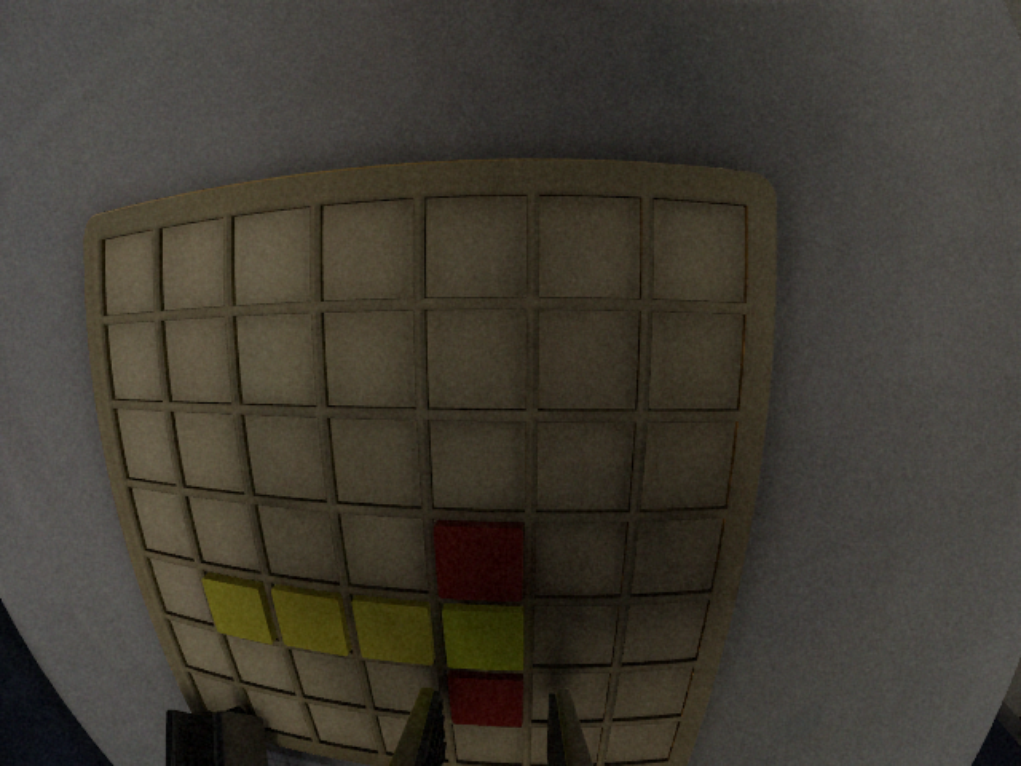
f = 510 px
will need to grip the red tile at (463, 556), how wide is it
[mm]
Roughly 25 mm.

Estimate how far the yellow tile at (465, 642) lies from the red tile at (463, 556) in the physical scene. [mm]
Close to 33 mm.

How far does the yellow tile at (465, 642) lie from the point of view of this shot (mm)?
146 mm, roughly.

